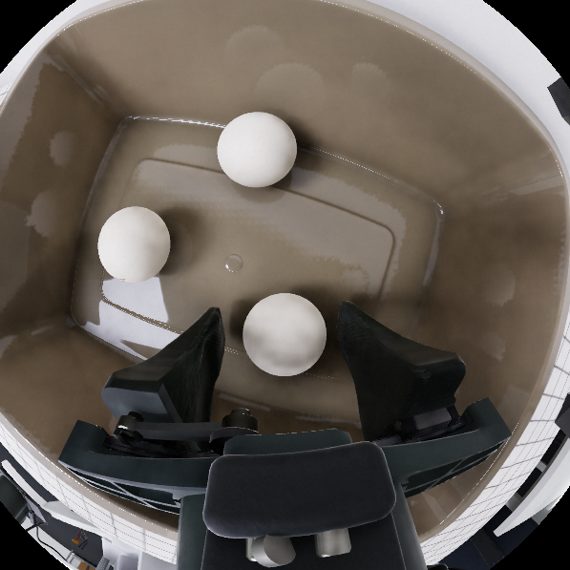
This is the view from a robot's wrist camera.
[INFO] the white table tennis ball at [297, 332] observed depth (inches): 3.8
[INFO] est. distance the white table tennis ball at [297, 332] to pixel [241, 423] (inches): 2.2
[INFO] measured depth of pixel [241, 423] (inches): 1.8
